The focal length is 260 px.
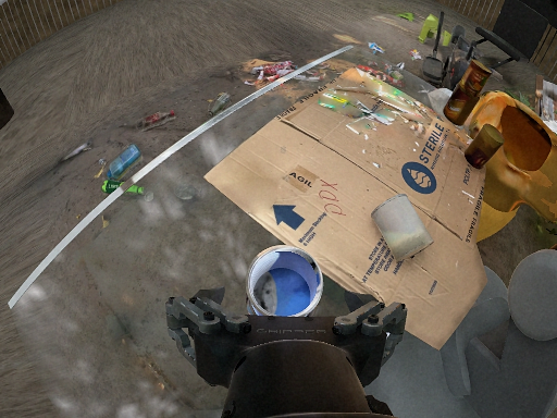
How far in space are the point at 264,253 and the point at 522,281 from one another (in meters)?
0.39

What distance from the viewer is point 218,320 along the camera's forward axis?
0.11 m

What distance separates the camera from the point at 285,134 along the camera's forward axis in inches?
21.23

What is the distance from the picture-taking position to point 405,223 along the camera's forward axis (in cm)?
36.9

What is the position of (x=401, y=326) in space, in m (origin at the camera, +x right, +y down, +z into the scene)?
(0.077, 0.073, 0.137)

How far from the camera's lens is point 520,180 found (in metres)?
0.53

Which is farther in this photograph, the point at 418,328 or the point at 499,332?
the point at 499,332

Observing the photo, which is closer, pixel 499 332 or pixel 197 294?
pixel 197 294

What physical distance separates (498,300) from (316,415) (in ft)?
2.40

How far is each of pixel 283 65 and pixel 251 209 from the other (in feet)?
4.74

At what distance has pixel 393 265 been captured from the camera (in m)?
0.40

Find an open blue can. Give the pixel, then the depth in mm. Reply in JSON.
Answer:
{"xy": [291, 277], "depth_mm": 280}

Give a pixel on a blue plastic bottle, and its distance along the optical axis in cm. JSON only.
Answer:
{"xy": [113, 167], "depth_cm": 99.9}

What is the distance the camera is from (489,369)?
318 mm

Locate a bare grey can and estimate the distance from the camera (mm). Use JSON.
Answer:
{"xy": [393, 229], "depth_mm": 379}

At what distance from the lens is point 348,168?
0.50 metres

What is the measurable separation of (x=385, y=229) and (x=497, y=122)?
22.16 inches

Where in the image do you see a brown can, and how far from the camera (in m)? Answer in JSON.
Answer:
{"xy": [480, 154], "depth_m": 0.500}

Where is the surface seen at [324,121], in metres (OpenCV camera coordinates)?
(0.108, -0.204, 0.571)

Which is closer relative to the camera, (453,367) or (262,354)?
(262,354)

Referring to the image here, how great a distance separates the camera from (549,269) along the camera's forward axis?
0.678ft
